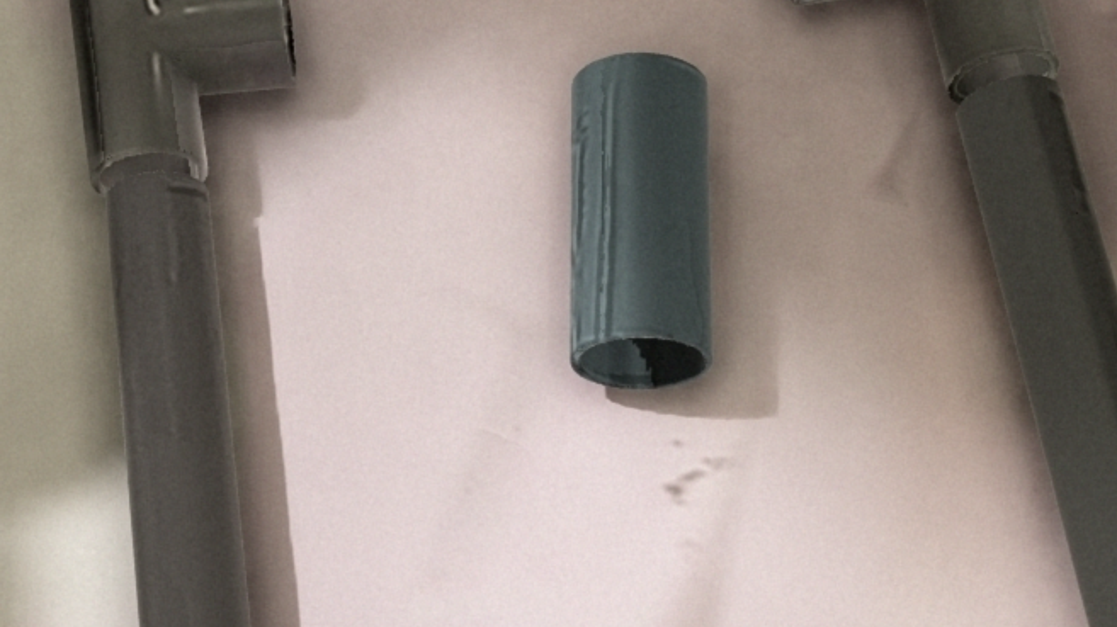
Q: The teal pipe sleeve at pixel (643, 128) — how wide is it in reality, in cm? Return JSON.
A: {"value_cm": 3.6}
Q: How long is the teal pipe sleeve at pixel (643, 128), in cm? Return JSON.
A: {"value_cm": 8.8}
